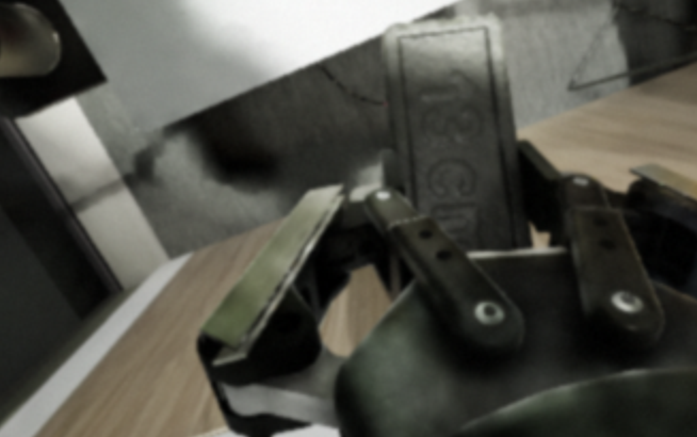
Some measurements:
Input: Point <122, 188> — depth, in centimeters? Use a full sentence.
Output: Along the camera's viewing axis, point <122, 188> is 140.4cm out.
Input: Point <186, 233> — depth, in centimeters? Use a full sentence.
Output: Along the camera's viewing axis, point <186, 233> is 146.3cm out.
Input: Point <506, 107> — depth, in centimeters? Use a full sentence.
Output: Along the camera's viewing axis, point <506, 107> is 15.3cm out.
